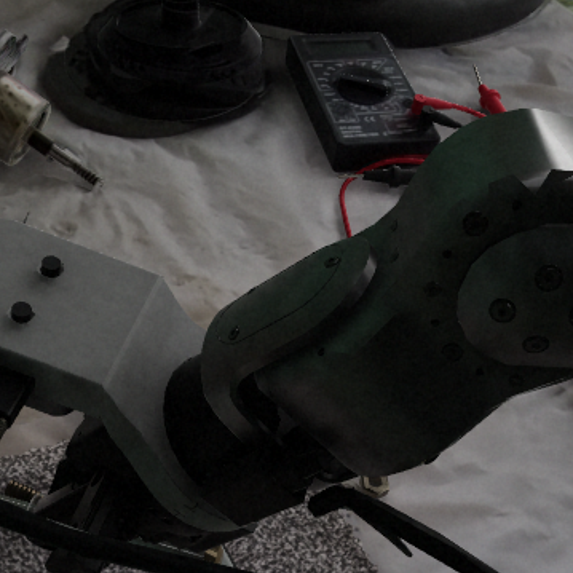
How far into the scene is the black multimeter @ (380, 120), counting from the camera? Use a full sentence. The depth of the black multimeter @ (380, 120) is 62.2 cm.
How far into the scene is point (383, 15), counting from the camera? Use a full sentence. The depth of point (383, 15) is 71.2 cm.
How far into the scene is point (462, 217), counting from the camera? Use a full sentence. The depth of point (462, 217) is 19.8 cm.
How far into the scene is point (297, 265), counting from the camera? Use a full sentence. The depth of point (297, 265) is 23.9 cm.
